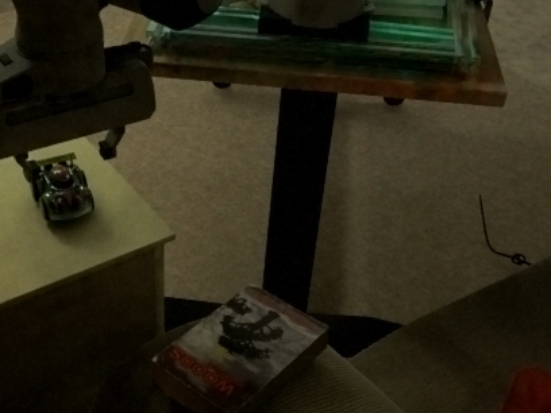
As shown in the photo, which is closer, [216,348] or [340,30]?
[216,348]

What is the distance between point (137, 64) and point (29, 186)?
0.241 metres

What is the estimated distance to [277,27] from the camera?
4.287ft

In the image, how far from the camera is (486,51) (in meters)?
1.398

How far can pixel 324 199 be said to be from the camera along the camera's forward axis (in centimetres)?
224.0

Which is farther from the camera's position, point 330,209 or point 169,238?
point 330,209

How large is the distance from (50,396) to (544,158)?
1837 millimetres

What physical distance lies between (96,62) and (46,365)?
0.363 metres

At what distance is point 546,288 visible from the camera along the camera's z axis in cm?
142.8

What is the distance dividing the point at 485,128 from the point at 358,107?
14.80 inches

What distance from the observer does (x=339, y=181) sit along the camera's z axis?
230.5cm

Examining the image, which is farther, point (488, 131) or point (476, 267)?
point (488, 131)

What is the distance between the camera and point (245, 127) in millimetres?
2479

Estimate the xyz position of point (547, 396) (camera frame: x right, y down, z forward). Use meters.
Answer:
(0.354, 0.248, 1.154)

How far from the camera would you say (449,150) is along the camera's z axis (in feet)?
8.076

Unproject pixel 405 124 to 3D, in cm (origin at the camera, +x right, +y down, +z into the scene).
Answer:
(38.6, -24.5, 255.2)

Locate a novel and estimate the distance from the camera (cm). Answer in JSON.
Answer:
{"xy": [259, 327], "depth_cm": 91.1}

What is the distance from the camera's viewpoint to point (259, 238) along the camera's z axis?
6.872 ft

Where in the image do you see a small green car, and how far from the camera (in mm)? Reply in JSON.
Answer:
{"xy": [53, 186], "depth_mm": 952}
